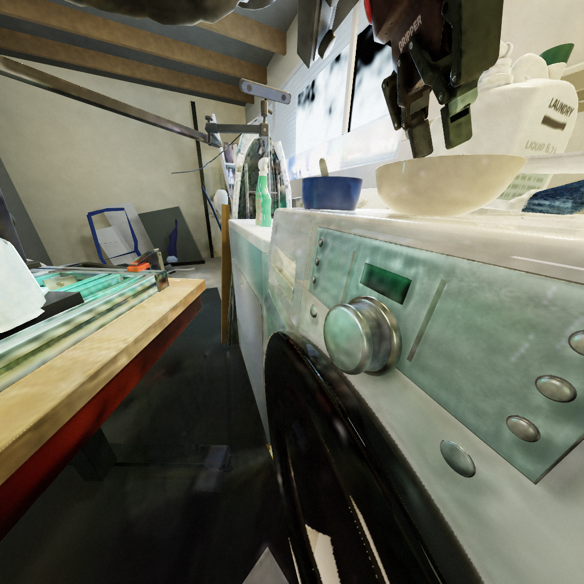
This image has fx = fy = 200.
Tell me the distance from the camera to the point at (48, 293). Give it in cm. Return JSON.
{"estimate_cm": 29.3}
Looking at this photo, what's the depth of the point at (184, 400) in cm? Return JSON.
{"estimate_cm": 112.4}
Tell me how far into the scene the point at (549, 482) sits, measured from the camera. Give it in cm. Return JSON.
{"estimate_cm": 7.3}
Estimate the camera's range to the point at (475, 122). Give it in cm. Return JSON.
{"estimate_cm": 33.9}
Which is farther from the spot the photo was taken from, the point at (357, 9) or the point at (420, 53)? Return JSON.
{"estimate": "point at (357, 9)"}
